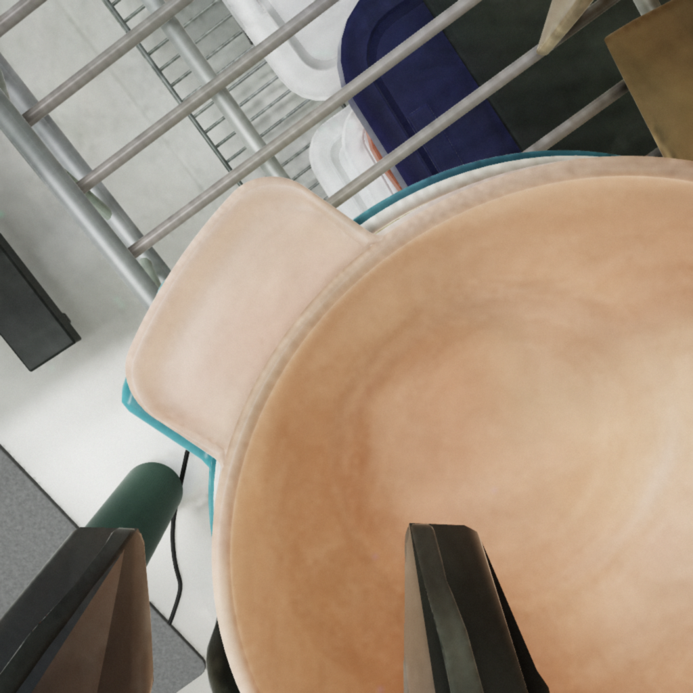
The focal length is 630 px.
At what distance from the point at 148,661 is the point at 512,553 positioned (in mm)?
104

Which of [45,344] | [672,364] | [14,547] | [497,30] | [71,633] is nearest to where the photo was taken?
[71,633]

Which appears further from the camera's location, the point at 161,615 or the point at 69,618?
the point at 161,615

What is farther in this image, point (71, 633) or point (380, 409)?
point (380, 409)

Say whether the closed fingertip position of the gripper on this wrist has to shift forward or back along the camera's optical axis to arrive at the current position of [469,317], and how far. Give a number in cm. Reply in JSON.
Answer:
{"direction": "forward", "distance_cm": 6.9}

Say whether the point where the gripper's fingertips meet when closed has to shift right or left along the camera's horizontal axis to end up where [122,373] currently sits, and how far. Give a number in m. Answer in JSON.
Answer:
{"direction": "left", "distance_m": 0.320}

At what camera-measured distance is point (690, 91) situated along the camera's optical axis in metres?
0.14

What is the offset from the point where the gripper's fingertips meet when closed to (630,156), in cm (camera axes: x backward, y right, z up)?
(-1.6, 4.7, 5.5)

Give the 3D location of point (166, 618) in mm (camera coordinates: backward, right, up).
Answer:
(-1004, -288, -436)

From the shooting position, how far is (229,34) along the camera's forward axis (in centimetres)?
82.6

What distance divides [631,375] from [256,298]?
0.318ft

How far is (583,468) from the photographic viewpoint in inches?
5.83

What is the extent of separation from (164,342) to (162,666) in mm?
1094

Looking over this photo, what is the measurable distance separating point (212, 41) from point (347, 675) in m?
0.86

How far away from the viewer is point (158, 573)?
3.237ft

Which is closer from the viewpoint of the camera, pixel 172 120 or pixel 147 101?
pixel 172 120

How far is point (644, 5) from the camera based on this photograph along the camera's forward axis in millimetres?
161

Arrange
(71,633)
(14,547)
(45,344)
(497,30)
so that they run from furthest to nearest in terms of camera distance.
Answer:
(14,547) → (45,344) → (497,30) → (71,633)

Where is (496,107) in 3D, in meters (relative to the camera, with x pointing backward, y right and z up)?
(-0.493, 0.118, 0.188)

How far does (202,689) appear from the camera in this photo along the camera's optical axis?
103.6 cm

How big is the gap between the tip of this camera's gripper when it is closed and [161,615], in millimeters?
1050

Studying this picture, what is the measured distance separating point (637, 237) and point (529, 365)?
1.44 inches

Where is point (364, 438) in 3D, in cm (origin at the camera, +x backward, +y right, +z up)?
(-14.2, 0.4, -2.1)

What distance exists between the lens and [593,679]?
13.8 centimetres

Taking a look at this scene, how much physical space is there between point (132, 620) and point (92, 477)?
3.183 ft

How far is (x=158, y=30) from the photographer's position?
32.28 inches

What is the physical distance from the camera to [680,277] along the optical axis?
0.12 metres
